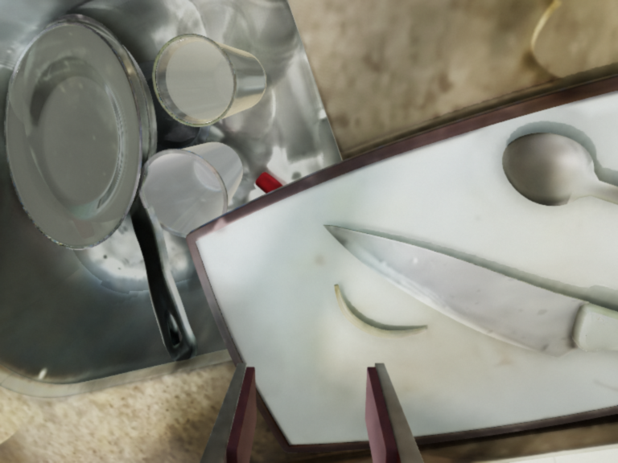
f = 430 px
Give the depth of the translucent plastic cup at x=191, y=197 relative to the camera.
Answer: Estimated at 46.4 centimetres.
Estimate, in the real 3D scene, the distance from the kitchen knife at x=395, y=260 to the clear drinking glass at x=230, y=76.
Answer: ~19.3 centimetres
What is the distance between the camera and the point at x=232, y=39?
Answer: 43.2 centimetres, roughly.
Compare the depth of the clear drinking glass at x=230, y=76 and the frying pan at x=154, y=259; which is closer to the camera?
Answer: Closer: the clear drinking glass
